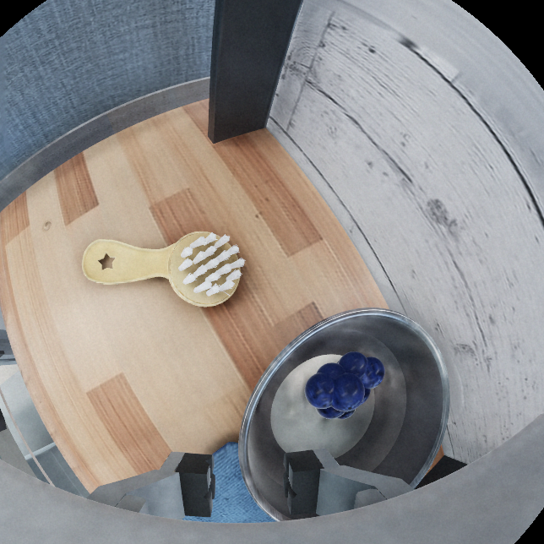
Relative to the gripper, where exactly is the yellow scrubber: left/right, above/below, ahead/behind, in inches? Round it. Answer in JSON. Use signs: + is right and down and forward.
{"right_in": -1, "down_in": -4, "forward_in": 1}
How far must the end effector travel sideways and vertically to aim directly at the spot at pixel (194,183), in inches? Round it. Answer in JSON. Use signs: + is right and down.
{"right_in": -1, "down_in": -6}
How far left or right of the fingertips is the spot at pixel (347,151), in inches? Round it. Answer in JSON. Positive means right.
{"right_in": 2}
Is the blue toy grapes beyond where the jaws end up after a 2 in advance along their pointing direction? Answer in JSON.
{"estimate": false}
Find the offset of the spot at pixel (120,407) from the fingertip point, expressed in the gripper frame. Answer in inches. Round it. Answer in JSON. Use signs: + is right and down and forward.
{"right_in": -3, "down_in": 0, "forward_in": 2}
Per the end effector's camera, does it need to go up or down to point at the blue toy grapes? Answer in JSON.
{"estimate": "up"}
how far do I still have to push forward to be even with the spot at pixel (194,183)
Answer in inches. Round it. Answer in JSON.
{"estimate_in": 2}
